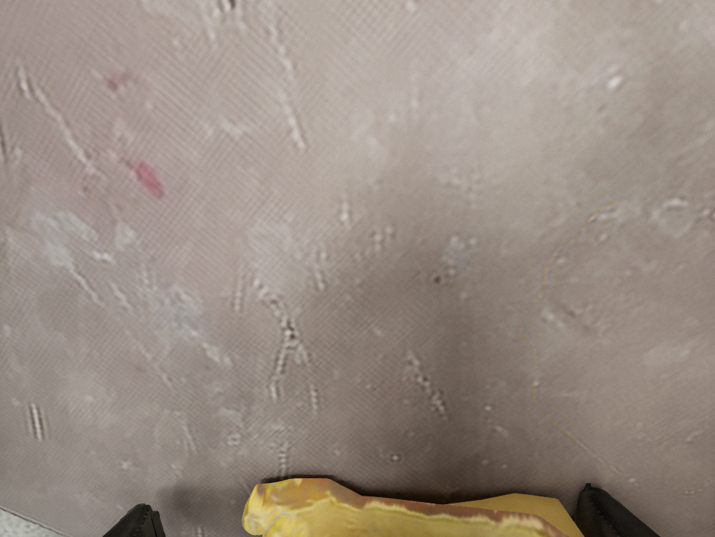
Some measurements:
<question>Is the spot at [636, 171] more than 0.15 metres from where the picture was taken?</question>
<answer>No</answer>
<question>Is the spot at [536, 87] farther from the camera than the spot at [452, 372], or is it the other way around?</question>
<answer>The spot at [452, 372]</answer>
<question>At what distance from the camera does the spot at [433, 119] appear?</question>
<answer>0.063 metres</answer>
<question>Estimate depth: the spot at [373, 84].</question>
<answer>0.061 metres</answer>
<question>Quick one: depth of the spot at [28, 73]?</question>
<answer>0.063 metres</answer>
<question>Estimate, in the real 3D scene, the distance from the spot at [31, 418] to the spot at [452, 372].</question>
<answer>0.083 metres</answer>
